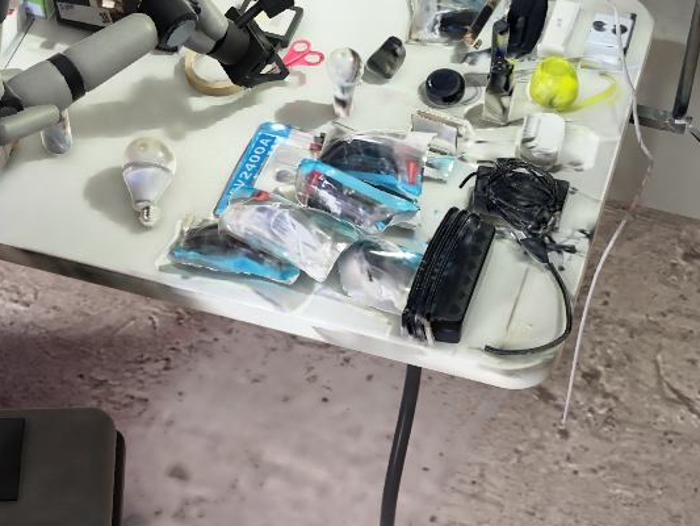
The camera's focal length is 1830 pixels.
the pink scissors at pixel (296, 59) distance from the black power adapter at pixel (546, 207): 0.4 meters.
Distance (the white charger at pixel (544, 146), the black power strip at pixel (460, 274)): 0.3 meters.
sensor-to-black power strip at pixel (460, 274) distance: 2.3 meters.
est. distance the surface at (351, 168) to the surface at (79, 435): 0.7 meters.
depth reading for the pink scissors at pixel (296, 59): 2.6 meters.
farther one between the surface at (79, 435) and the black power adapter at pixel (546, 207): The surface at (79, 435).
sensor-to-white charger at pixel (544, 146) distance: 2.5 meters.
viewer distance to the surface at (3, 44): 2.6 meters.
